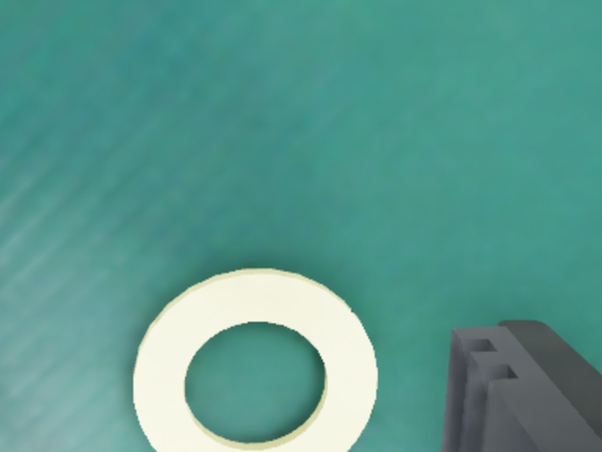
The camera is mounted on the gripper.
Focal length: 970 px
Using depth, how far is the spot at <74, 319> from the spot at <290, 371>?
2.2 centimetres.
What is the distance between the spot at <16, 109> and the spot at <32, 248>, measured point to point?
1.3 centimetres.
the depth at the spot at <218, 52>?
8.4 centimetres.
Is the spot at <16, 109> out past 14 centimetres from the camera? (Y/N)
N.
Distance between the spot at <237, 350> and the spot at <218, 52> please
2.9 centimetres.
